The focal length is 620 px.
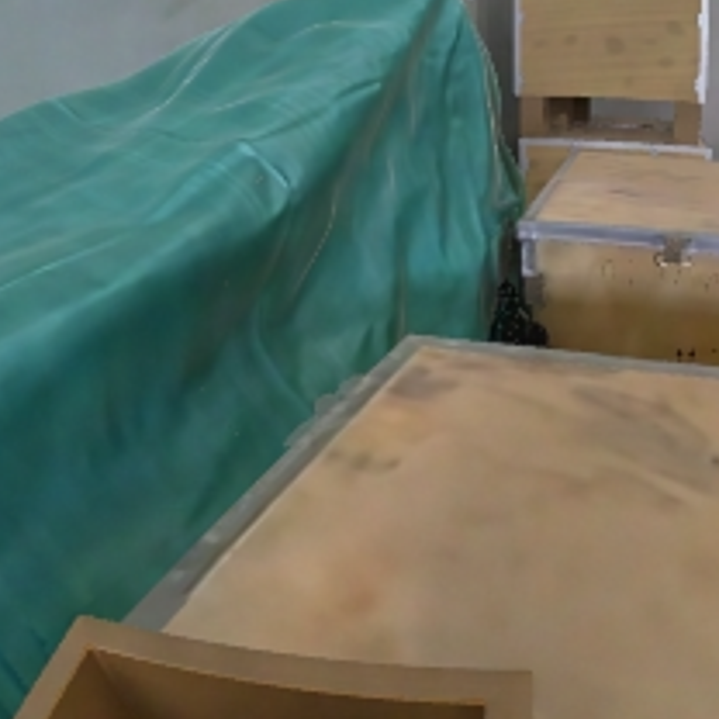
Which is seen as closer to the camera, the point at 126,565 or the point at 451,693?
the point at 451,693

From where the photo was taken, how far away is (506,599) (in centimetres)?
21.6

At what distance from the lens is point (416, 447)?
32.1 cm

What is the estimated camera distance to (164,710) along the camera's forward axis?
0.320 feet

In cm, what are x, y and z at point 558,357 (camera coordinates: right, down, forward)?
(13.2, -0.1, 39.8)

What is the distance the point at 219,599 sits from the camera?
0.24m

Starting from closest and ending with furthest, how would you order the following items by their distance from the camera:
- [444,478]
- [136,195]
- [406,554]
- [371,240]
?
[406,554], [444,478], [136,195], [371,240]

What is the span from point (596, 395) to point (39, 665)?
13.51 inches

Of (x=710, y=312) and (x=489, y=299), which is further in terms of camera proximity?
(x=489, y=299)

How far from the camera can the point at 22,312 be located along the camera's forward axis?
0.27 meters

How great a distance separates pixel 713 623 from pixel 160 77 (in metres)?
0.67

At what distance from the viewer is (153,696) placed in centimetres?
9.6

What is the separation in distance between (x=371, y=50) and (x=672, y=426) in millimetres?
433

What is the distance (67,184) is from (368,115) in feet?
0.84

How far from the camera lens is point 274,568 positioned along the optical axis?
0.820ft

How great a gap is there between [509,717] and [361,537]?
192 mm

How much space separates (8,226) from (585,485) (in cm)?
38.8

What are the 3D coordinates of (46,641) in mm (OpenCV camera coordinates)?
(-166, 137, 269)

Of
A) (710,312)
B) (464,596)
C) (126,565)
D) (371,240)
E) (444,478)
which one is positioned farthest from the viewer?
(710,312)

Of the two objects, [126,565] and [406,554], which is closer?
[406,554]

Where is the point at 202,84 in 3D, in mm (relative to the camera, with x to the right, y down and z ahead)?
(-152, -240, 513)

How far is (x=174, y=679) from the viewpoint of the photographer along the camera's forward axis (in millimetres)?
91

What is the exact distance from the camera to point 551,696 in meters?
0.17
